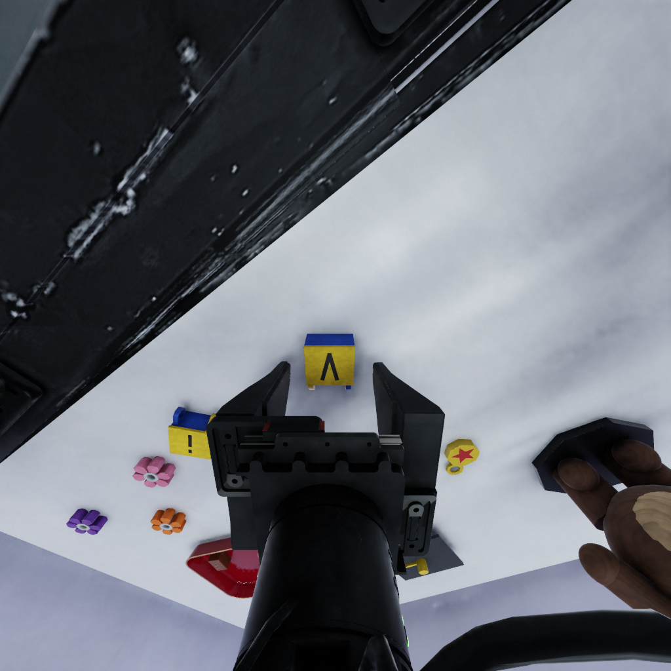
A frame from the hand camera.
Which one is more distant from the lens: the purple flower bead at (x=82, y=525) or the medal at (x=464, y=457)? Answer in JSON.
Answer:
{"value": "purple flower bead"}
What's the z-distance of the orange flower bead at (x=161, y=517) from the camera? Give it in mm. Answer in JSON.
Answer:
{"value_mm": 333}
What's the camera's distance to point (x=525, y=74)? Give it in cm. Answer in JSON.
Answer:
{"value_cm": 14.3}
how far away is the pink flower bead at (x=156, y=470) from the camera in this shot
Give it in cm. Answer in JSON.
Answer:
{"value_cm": 28.7}
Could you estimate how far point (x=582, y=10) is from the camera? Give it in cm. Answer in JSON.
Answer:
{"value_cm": 13.2}
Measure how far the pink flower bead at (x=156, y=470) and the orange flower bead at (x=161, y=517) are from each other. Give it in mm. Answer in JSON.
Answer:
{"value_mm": 108}
